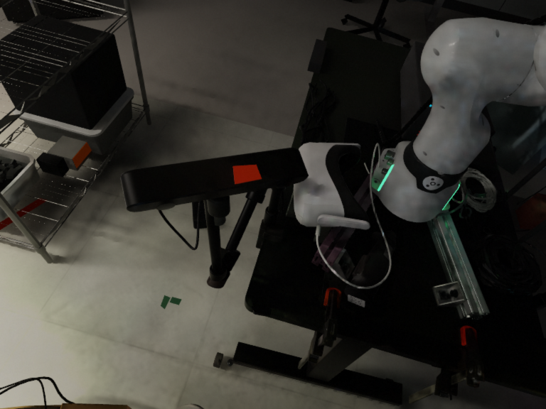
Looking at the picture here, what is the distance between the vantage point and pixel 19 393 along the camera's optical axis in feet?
3.668

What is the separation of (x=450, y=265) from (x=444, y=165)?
0.222 meters

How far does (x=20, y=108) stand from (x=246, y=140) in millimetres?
1061

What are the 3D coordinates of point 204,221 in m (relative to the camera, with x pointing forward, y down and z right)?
(1.536, 0.078, -0.309)

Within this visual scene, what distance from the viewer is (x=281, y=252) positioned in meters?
0.712

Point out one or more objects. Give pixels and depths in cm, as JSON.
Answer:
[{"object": "white black equipment", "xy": [326, 201], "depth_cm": 60.4}]

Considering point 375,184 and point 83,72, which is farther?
point 83,72

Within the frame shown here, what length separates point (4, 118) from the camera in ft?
3.271

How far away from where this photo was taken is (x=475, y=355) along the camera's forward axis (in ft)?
1.955

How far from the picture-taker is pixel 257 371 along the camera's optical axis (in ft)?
4.122

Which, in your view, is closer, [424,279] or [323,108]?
[424,279]

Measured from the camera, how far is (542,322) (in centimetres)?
154.4

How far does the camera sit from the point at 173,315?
1334mm

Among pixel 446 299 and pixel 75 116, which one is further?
pixel 75 116

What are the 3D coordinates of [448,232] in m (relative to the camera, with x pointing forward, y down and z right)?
(0.749, 0.062, 0.384)

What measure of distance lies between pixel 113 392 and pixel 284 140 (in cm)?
147.2

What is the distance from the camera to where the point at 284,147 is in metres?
1.988

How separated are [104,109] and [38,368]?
104.7 centimetres
